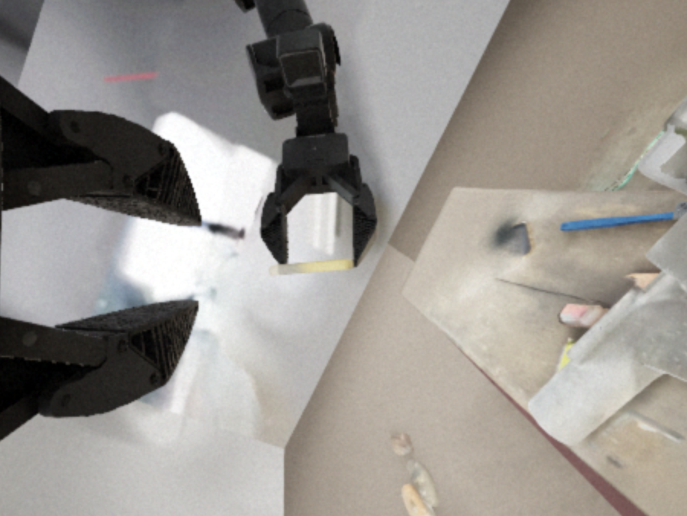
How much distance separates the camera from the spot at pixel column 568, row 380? The depth is 355 mm.
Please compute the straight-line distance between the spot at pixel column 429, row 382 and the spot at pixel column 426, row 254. My estimate is 1194 mm.
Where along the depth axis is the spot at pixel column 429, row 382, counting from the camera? Its depth is about 1876 mm.
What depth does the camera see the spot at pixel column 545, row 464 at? Roughly 1149 mm from the viewpoint.
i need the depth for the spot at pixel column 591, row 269 Looks like 451 mm.
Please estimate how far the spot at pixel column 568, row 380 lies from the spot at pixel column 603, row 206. approx 236 mm
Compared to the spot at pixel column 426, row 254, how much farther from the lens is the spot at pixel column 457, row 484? By about 555 mm.
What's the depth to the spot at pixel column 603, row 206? The depth is 474 mm.
